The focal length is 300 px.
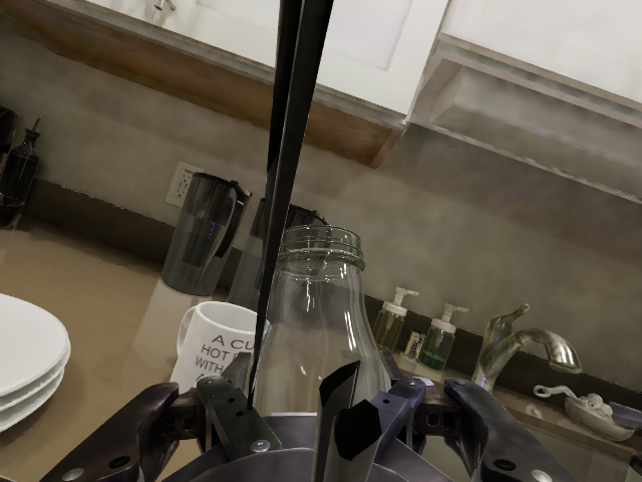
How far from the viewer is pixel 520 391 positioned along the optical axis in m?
0.80

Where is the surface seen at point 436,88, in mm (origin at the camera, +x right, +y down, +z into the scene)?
(257, -337, 662)

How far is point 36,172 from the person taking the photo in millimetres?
821

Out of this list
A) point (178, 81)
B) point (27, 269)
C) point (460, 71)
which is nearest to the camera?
point (27, 269)

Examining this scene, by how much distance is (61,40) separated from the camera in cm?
75.0

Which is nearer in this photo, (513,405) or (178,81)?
(513,405)

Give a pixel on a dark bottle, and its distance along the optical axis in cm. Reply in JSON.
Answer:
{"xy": [16, 187], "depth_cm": 77.1}

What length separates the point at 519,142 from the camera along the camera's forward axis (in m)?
0.62

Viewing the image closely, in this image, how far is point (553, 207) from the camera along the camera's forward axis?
2.672 feet

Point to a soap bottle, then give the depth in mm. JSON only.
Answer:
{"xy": [390, 315], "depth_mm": 722}

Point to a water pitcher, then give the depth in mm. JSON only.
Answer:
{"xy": [203, 223], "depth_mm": 626}

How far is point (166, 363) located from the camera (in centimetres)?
36.2

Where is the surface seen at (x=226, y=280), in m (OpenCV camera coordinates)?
(-0.257, 0.107, 0.809)

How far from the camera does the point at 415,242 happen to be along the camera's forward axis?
81.5cm

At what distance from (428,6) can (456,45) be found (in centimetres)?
7.9

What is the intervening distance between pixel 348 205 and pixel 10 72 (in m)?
1.00

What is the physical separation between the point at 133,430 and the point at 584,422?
962mm

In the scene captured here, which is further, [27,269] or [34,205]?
[34,205]

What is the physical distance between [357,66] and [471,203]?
51.0 centimetres

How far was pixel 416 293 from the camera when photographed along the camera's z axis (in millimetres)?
722
